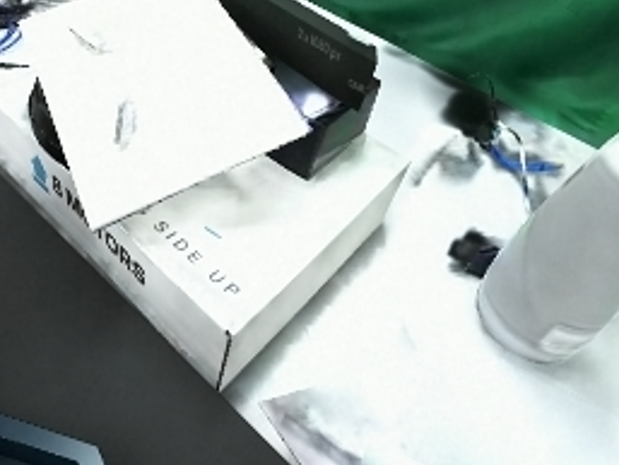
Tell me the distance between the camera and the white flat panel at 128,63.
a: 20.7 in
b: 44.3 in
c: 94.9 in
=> a
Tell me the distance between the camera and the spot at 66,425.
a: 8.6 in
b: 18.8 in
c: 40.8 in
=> b
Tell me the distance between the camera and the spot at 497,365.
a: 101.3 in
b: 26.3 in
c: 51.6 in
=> b
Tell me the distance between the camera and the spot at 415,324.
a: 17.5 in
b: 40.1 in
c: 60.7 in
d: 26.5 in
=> d
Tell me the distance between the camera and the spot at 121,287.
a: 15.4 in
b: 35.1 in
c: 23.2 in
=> c
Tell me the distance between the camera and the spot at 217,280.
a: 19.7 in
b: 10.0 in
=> a
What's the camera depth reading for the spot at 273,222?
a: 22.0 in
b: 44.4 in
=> a
